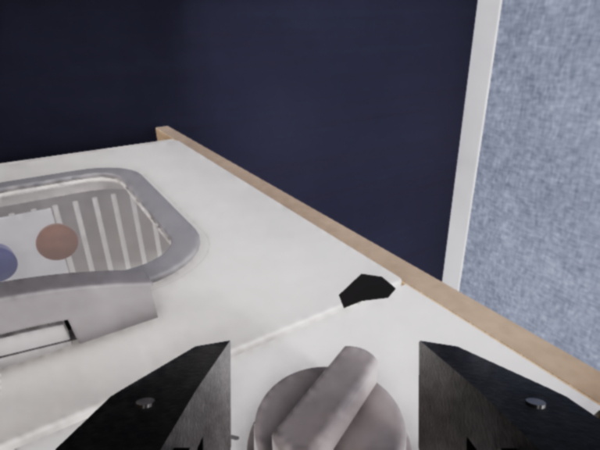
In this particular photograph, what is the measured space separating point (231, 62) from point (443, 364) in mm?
529

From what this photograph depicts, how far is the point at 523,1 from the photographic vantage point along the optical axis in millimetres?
679

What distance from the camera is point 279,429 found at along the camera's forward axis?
0.325 feet

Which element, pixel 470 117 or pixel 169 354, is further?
pixel 470 117

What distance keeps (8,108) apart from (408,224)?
2.190 ft

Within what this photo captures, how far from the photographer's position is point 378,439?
0.107 metres

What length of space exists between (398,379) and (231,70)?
491 mm

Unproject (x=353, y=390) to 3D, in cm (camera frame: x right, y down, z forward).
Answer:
(1.4, 4.2, 11.0)

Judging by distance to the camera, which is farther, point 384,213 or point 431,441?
point 384,213

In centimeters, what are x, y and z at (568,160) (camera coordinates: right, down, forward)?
(42.8, -10.3, 68.6)

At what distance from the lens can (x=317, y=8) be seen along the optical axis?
582 millimetres

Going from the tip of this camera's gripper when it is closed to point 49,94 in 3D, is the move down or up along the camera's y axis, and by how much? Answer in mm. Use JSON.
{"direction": "up", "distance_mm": 176}

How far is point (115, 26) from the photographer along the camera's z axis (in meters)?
0.462

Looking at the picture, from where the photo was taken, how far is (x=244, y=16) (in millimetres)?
532

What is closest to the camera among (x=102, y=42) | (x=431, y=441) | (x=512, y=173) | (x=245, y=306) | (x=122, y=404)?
(x=122, y=404)

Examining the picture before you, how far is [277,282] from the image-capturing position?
0.189 metres

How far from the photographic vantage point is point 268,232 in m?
0.234

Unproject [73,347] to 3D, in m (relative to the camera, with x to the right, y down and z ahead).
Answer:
(-0.080, 0.043, 0.152)

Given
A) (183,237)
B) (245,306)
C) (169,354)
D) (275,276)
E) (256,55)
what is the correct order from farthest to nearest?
(256,55)
(183,237)
(275,276)
(245,306)
(169,354)

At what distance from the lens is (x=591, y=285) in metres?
0.708

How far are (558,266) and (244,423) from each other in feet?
2.549

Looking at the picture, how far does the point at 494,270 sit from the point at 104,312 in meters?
0.847

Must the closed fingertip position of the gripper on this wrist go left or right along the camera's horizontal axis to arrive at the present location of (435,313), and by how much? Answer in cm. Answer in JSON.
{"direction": "right", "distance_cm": 4.8}

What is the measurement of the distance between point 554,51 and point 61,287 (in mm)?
755

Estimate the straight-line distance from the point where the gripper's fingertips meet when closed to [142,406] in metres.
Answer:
0.050

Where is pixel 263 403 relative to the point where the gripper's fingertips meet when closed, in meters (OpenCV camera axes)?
(-0.016, 0.010, 0.019)

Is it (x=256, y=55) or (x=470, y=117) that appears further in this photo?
(x=470, y=117)
